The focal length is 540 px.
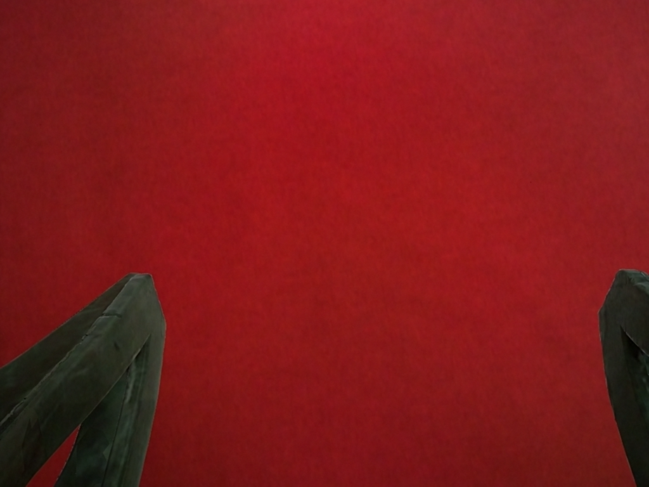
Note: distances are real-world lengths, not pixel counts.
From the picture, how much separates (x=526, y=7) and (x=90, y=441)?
340 millimetres

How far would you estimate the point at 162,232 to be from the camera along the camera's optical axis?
311 millimetres

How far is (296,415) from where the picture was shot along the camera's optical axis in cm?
29.6

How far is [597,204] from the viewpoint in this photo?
0.31 m

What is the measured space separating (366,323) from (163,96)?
0.18m

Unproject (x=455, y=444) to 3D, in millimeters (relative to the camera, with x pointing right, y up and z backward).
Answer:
(71, -109, -294)

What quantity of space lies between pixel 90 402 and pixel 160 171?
253mm

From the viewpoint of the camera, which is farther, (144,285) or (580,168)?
(580,168)

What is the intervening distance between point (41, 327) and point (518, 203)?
0.28m

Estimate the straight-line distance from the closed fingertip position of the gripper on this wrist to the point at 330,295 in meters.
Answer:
0.20

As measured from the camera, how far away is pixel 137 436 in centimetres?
9.6

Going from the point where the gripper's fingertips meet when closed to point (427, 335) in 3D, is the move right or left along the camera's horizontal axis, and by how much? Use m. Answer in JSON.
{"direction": "right", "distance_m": 0.046}

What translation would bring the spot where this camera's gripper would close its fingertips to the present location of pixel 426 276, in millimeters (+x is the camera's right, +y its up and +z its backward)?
(47, -8, -198)

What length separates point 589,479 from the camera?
0.29m

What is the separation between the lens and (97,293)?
0.30 metres

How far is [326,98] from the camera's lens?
12.65 inches

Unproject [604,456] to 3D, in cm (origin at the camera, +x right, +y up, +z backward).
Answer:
(15.3, -11.6, -29.4)

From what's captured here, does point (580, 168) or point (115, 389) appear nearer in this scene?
point (115, 389)

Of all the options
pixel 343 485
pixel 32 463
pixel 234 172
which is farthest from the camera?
pixel 234 172

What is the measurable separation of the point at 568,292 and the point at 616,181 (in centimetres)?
7.2

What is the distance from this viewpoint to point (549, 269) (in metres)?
0.31

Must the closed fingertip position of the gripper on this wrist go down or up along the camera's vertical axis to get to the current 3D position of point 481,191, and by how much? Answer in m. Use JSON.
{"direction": "up", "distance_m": 0.041}

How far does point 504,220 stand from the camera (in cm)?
31.2

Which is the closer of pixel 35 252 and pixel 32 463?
pixel 32 463

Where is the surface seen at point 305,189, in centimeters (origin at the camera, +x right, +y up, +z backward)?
(-1.1, 3.2, -31.4)

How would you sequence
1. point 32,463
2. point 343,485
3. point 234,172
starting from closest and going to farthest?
point 32,463, point 343,485, point 234,172

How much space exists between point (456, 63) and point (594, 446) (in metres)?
0.23
